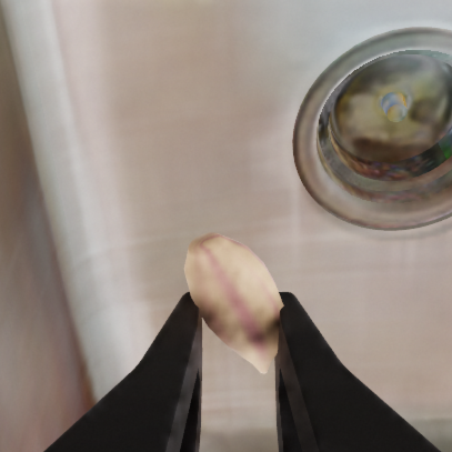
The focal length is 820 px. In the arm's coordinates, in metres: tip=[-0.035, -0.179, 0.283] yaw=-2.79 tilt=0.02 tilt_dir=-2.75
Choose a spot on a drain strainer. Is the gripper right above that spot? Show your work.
Drain strainer: at (444, 120)
Spot straight below the gripper: above the image
Offset right in the image: about 0.112 m
Offset up in the image: about -0.099 m
Image right, in the arm's axes = (cos(yaw), sin(yaw)) = (cos(-2.79), sin(-2.79)) = (-0.939, -0.344)
Image up, in the arm's axes = (-sin(yaw), cos(yaw)) = (0.344, -0.939)
Move = offset right * image right + offset up * image up = 0.112 * (-0.939, -0.344) + (-0.099) * (0.344, -0.939) = (-0.139, 0.054) m
Goal = tip + move = (-0.035, -0.179) + (-0.139, 0.054) = (-0.174, -0.125) m
Length of the move = sqrt((-0.139)^2 + 0.054^2) = 0.149 m
Lined up (within 0.02 m)? 0.149 >= 0.02, so no
